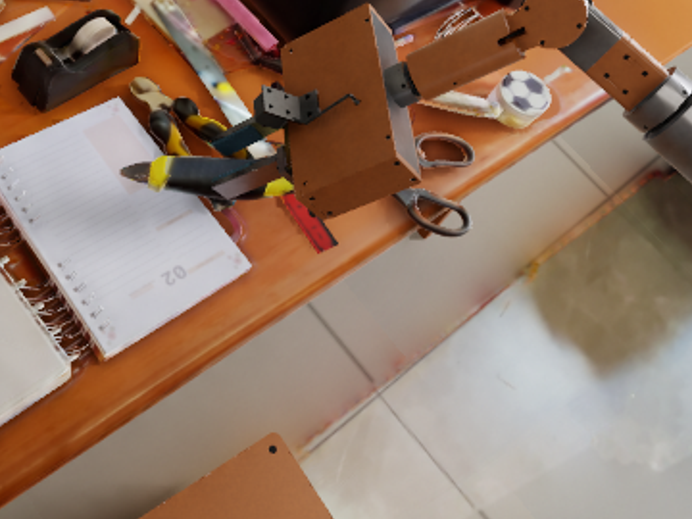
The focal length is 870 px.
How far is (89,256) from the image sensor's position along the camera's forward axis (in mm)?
734

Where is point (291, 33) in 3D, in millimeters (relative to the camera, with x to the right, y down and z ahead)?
(-58, -239, 905)

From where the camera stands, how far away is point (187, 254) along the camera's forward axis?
770mm

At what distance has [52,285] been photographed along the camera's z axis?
72.5cm

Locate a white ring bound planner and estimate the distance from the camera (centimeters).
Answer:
(87, 250), 73.6 centimeters

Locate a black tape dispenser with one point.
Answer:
(49,66)

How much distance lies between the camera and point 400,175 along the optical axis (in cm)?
65.6

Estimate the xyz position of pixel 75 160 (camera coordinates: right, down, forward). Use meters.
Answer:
(-0.247, -0.090, 0.773)

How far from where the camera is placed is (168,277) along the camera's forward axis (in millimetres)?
752

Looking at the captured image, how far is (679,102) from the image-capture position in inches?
25.82

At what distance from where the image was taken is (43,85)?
30.36 inches

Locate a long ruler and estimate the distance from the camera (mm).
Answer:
(229, 104), 864 mm

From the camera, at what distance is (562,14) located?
0.629 m
